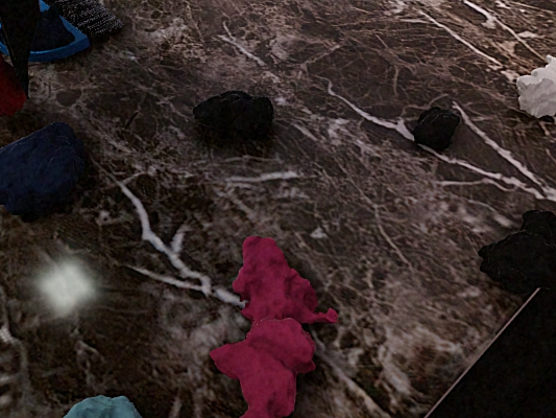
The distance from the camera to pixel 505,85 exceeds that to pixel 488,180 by 5.7 cm.
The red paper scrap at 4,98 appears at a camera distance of 33.7 cm.
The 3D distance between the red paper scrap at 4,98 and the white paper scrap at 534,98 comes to 32.5 cm.
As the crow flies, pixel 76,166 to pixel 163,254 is 7.3 cm.
